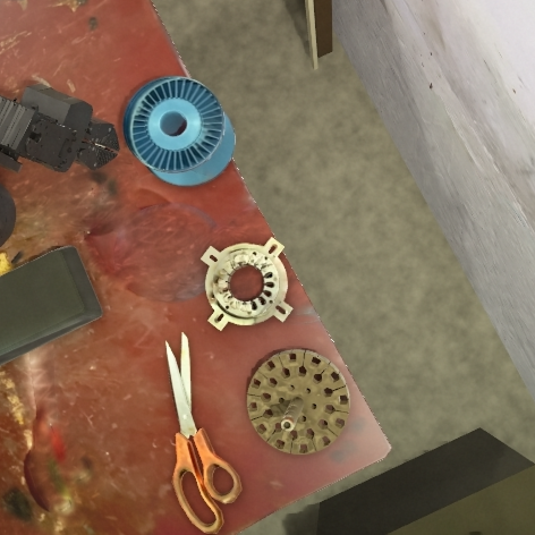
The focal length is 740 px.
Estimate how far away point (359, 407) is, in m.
0.98
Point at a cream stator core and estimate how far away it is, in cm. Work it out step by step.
Location: (236, 310)
Edges: (240, 243), (252, 325)
Apparent span = sqrt((252 - 240)**2 + (325 - 243)**2) = 83 px
Real span ~ 11.1 cm
Depth = focal length * real span / apparent span = 740 * 11.1 / 83 = 99.0 cm
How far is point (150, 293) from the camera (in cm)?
102.4
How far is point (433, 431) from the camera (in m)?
1.68
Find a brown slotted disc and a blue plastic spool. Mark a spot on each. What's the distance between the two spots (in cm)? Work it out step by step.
Brown slotted disc: at (294, 415), depth ~ 88.8 cm
Blue plastic spool: at (205, 128), depth ~ 96.0 cm
Gap in the image plane ~ 37.1 cm
Depth gap = 96.0 - 88.8 = 7.2 cm
Straight-line distance = sqrt(gap in the image plane**2 + depth gap**2) = sqrt(37.1**2 + 7.2**2) = 37.8 cm
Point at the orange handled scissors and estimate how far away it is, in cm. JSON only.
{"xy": [177, 388], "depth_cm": 99.1}
